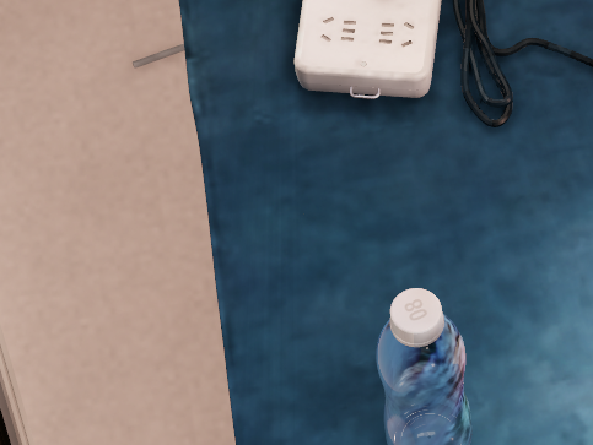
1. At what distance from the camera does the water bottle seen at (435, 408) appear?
Approximately 2.68 meters.
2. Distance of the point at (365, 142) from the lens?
Around 2.88 meters.
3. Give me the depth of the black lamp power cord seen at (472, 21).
Somewhere near 2.90 meters.
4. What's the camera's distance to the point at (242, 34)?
The depth is 2.93 meters.
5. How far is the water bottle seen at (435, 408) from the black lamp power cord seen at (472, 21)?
Straight line: 0.33 meters.
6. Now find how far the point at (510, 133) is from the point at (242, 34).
Around 0.19 meters, point to point.
